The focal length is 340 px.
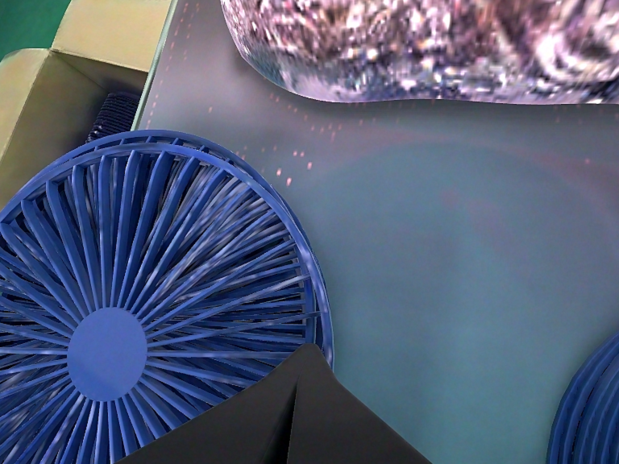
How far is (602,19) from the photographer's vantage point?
9.8 cm

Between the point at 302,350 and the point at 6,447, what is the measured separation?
109 mm

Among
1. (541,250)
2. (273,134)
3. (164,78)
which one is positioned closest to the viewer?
(541,250)

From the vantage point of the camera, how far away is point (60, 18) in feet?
4.35

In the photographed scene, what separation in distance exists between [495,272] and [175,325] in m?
0.12

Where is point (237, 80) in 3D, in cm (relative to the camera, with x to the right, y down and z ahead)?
(-3.7, -8.0, 18.0)

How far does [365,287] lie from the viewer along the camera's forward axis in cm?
14.1

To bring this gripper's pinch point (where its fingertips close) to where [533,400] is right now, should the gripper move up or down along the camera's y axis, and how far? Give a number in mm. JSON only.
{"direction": "down", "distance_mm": 23}

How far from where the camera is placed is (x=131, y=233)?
0.13 meters

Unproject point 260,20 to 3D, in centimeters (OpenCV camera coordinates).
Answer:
(-1.9, -8.4, 13.5)

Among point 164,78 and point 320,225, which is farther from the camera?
point 164,78

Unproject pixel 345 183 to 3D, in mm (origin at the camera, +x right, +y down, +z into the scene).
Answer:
(17, -22, 153)

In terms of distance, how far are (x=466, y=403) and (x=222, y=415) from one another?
11.0cm

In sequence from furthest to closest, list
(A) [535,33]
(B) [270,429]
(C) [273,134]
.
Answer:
(C) [273,134] → (A) [535,33] → (B) [270,429]

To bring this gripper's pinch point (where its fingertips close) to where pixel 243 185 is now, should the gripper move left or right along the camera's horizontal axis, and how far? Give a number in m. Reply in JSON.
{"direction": "left", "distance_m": 0.024}

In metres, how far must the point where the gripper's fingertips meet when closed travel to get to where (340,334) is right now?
0.04

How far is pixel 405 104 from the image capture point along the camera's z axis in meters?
0.15

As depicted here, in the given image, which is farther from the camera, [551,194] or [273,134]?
[273,134]

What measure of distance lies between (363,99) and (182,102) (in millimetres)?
102

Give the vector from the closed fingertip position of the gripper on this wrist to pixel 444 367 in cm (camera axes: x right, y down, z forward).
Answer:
(5.2, 1.4, 2.8)

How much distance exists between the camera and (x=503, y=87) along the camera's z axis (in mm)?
119

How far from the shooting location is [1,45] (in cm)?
137.7

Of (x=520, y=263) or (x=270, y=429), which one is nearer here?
(x=270, y=429)

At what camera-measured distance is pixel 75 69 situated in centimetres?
79.6

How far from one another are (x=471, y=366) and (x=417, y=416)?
1.09 inches

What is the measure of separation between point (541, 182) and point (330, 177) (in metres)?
0.09

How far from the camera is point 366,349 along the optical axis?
0.14m
